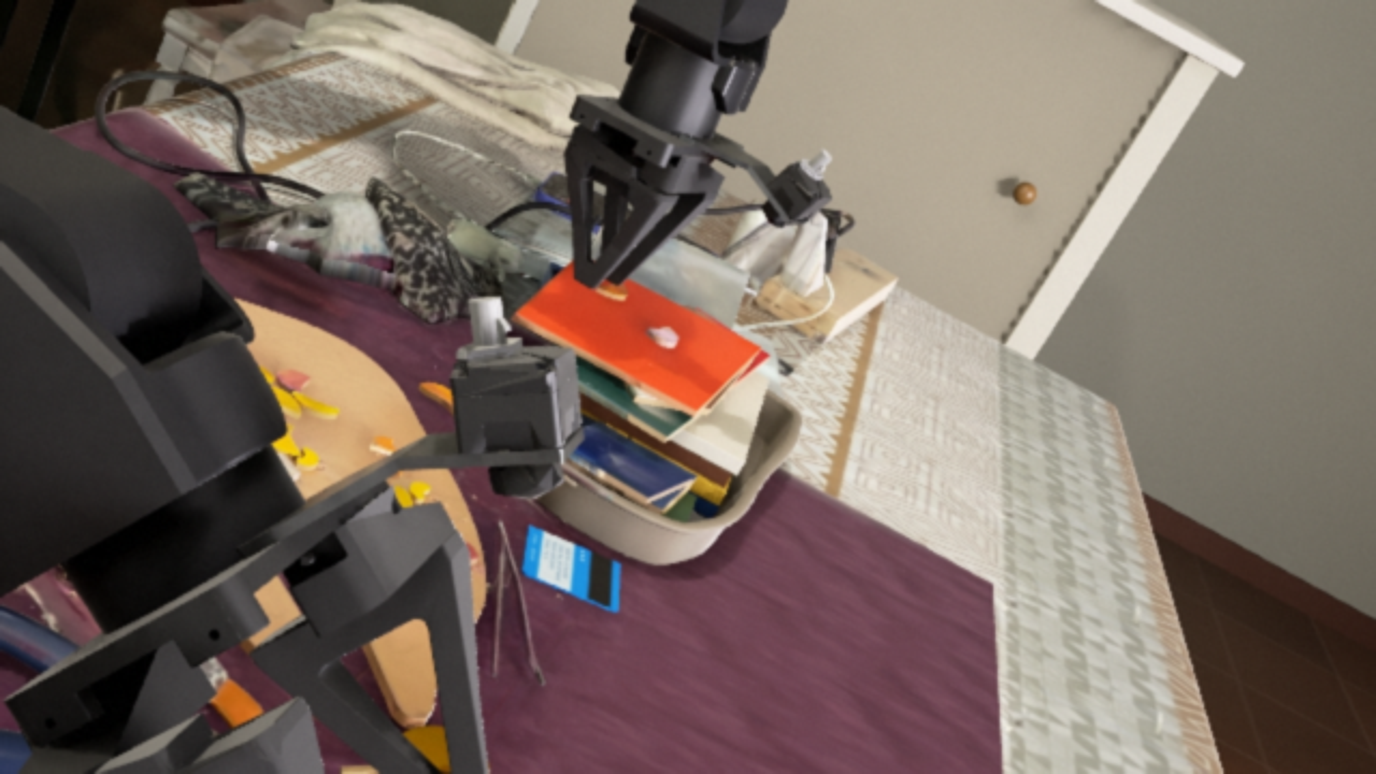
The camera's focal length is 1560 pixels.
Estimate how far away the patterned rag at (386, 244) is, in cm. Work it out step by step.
Actual span ≈ 21.7 cm
Edges: (189, 175), (503, 286)
Span in pixels = √((503 - 189)² + (286 - 175)²) = 333 px
Depth = focal length · actual span / span in pixels = 1560 · 21.7 / 333 = 101.7 cm
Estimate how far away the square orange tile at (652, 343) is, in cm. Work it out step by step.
Actual span ≈ 12.7 cm
Edges: (544, 287), (728, 382)
Span in pixels = √((728 - 544)² + (382 - 287)²) = 207 px
Depth = focal length · actual span / span in pixels = 1560 · 12.7 / 207 = 95.7 cm
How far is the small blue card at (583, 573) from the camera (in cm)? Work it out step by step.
Actual span ≈ 5.4 cm
Edges: (524, 549), (619, 588)
Span in pixels = √((619 - 524)² + (588 - 549)²) = 103 px
Depth = focal length · actual span / span in pixels = 1560 · 5.4 / 103 = 81.8 cm
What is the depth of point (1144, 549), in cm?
128.8
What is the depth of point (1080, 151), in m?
2.194
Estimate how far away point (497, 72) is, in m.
1.467
